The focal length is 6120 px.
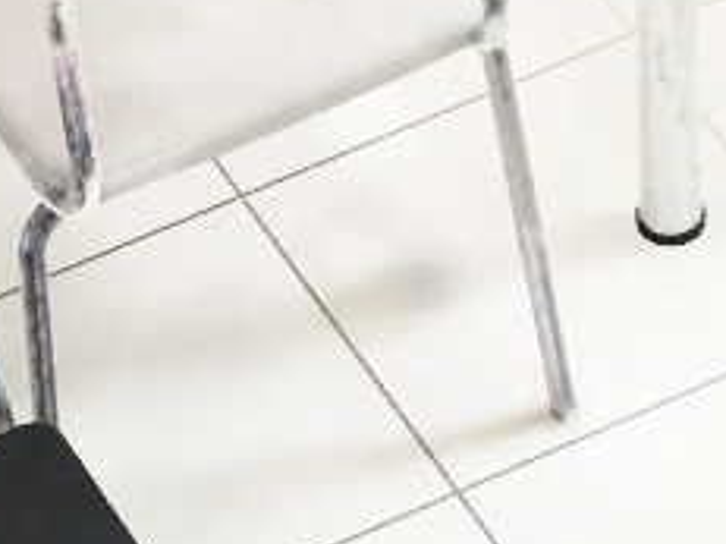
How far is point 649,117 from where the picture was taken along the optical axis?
16.383 ft

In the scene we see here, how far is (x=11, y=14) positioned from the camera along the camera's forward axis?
15.292 feet

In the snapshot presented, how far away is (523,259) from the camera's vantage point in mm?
4860

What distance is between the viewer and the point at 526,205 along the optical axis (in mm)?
4820

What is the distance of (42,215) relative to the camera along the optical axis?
15.076 ft

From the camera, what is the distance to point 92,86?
460.4 cm

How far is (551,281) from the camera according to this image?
4.877 meters

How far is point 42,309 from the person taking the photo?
15.203 feet
